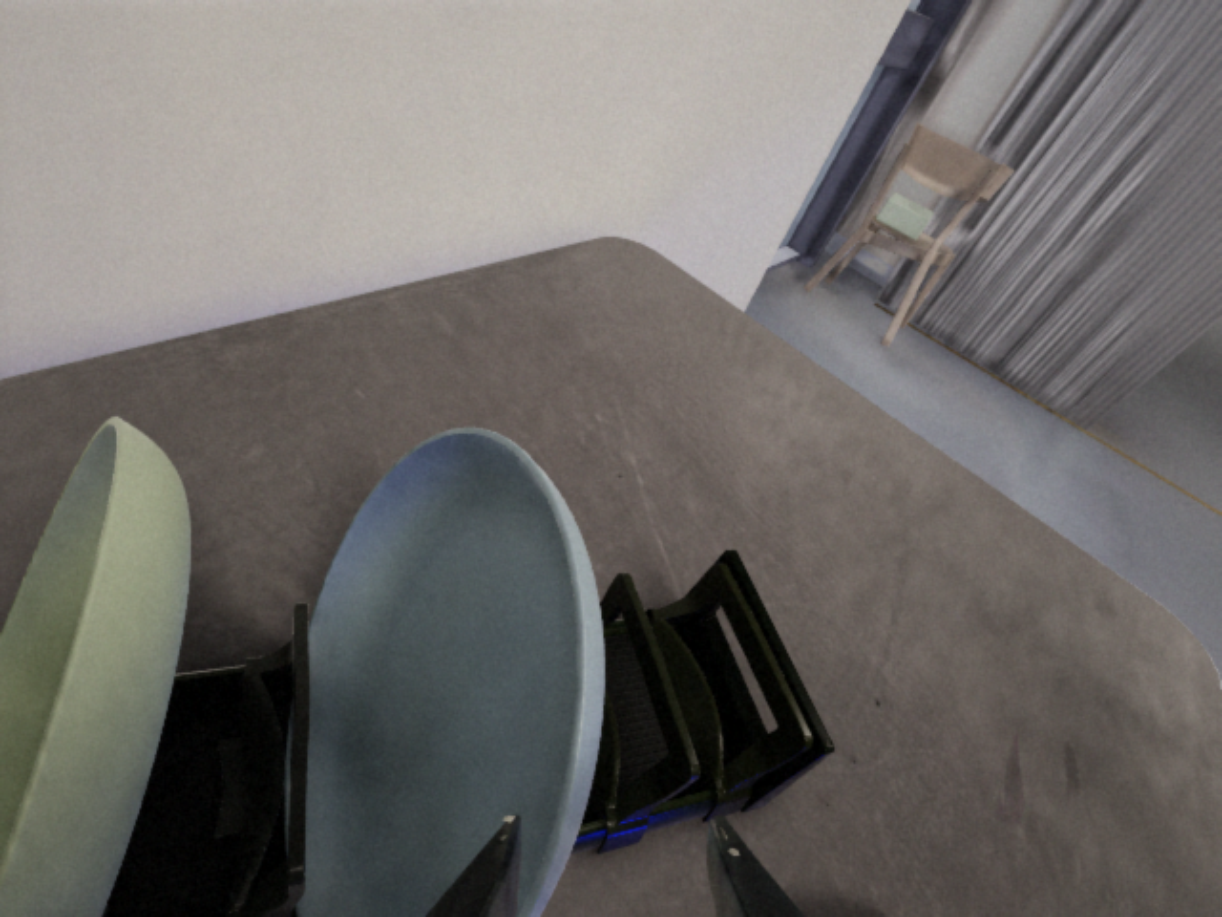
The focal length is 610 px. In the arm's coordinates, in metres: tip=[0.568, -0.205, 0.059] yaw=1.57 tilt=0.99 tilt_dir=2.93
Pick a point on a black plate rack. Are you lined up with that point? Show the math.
Black plate rack: at (709, 738)
Going straight down, the gripper lands at: (554, 888)
Offset right in the picture ≈ 0.107 m
Offset up in the picture ≈ 0.092 m
Picture right, in the arm's axes = (cos(yaw), sin(yaw)) = (cos(1.57), sin(1.57)) = (0.001, 1.000)
Picture up, in the arm's axes = (-sin(yaw), cos(yaw)) = (-1.000, 0.001)
Move = offset right · picture right + offset up · picture up = 0.107 · (0.001, 1.000) + 0.092 · (-1.000, 0.001) = (-0.092, 0.107) m
Goal = tip + move = (0.568, -0.205) + (-0.092, 0.107) = (0.476, -0.098) m
Length of the move = √((-0.092)² + 0.107²) = 0.141 m
Lined up (within 0.02 m)? 0.141 ≥ 0.02, so no
